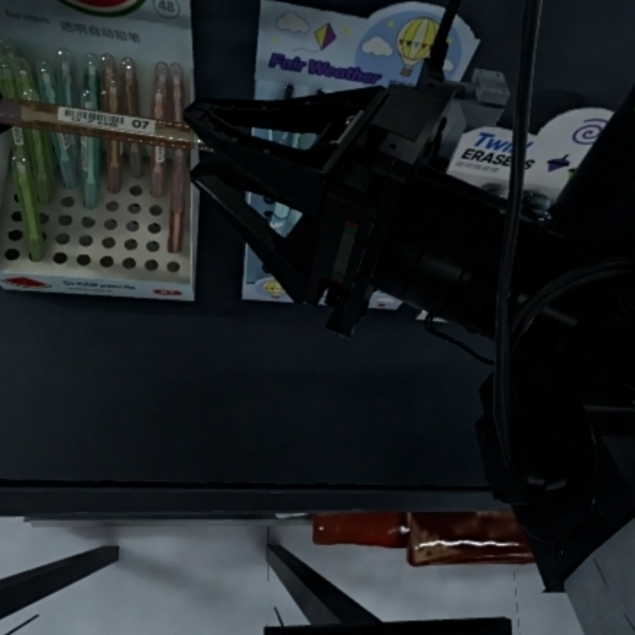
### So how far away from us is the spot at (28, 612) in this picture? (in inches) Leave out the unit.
53

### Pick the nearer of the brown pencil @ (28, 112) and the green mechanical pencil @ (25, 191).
brown pencil

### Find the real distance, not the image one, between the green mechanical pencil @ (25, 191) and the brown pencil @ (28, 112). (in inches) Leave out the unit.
6

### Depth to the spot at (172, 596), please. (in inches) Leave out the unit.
56

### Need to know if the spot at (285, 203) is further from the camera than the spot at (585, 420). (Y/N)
Y

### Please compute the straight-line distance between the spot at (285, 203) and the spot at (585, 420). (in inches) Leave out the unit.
7

